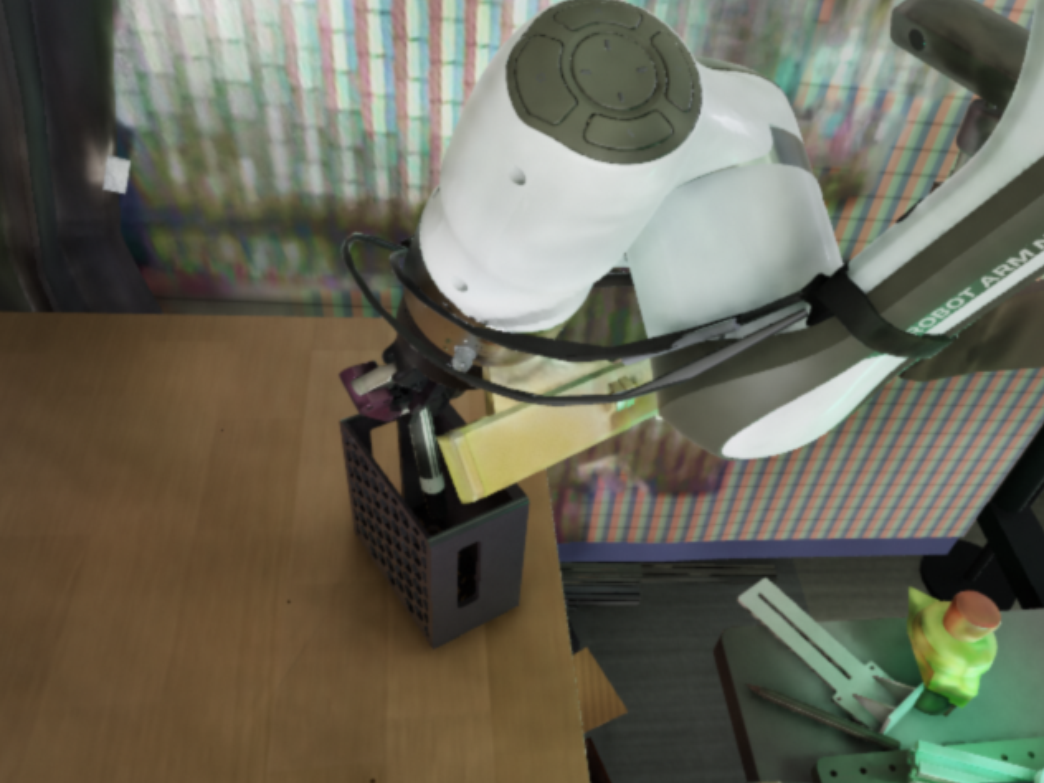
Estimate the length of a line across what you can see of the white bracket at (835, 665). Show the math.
Physical size ≈ 17.2 cm
Endpoints: (736, 599), (905, 712)
Size in pixels = √((905 − 736)² + (712 − 599)²) = 203 px
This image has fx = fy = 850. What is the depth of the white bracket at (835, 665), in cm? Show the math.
Depth = focal length × physical size / size in pixels = 850 × 17.2 / 203 = 72.0 cm
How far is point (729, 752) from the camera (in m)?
1.58
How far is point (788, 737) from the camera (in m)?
0.70
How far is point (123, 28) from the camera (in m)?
0.88
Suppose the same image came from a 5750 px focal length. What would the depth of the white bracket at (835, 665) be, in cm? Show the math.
Depth = focal length × physical size / size in pixels = 5750 × 17.2 / 203 = 487.2 cm
